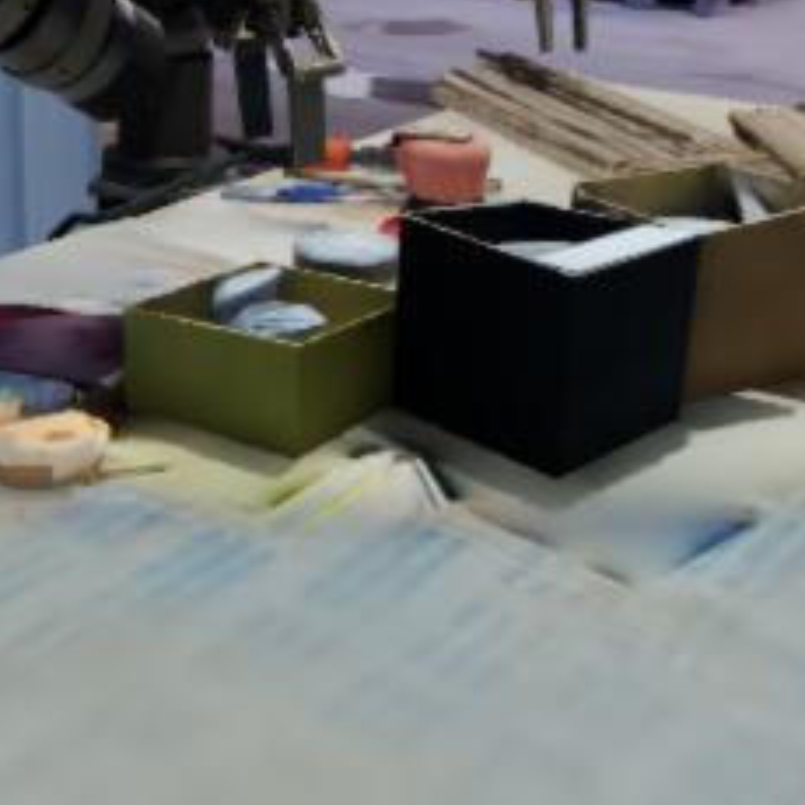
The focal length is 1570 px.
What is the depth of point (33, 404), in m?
0.91
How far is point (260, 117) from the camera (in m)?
1.03
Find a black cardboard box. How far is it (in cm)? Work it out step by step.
Pixel: (477, 358)
Edges: (395, 320), (685, 355)
Apparent size = √((685 - 395)² + (355 - 320)²) = 292 px
Actual size ≈ 17.7 cm
Depth = focal length · actual size / apparent size = 1570 · 17.7 / 292 = 95.2 cm
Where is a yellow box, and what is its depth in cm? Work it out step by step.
Pixel: (187, 365)
Edges: (123, 327), (391, 384)
Apparent size = √((391 - 123)² + (384 - 327)²) = 274 px
Actual size ≈ 16.8 cm
Depth = focal length · actual size / apparent size = 1570 · 16.8 / 274 = 96.3 cm
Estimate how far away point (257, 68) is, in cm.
101.7
